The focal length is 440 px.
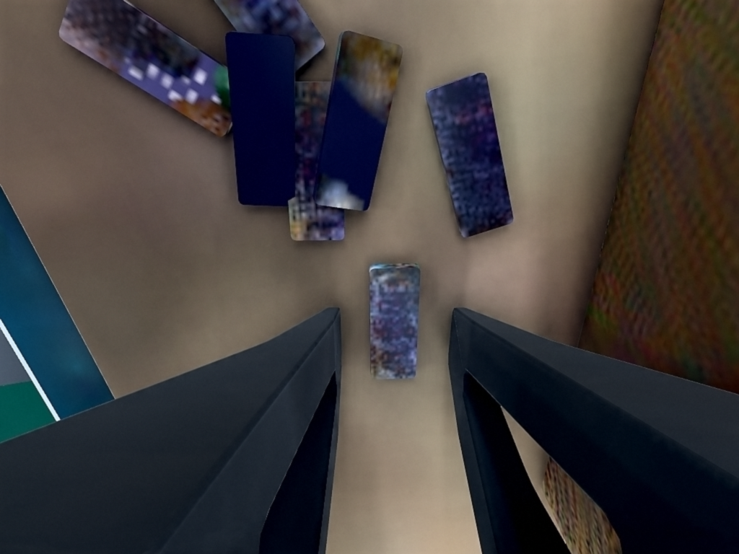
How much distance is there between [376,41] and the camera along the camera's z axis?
6.8 cm

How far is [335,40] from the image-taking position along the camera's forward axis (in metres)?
0.07

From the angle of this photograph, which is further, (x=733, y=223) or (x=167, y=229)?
(x=167, y=229)

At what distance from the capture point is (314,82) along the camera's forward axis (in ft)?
0.23

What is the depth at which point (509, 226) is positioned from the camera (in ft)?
0.28

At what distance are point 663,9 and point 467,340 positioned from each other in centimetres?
6.3

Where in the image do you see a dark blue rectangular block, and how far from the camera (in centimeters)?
(252,70), 6.8 centimeters

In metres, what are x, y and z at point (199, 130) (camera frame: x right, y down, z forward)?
(-0.030, -0.026, 0.076)

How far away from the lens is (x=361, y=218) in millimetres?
84

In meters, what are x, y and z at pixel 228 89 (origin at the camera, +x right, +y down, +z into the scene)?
(-0.023, -0.031, 0.071)

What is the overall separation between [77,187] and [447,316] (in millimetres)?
76

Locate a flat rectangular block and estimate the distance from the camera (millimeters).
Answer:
[390,324], 92 millimeters

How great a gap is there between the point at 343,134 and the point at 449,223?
1.07 inches

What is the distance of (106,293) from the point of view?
3.51 inches

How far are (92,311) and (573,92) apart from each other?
102 mm

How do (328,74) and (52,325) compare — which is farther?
(52,325)

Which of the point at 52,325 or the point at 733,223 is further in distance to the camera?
the point at 52,325

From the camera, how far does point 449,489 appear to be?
11.9 centimetres

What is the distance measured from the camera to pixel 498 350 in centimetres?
6.2
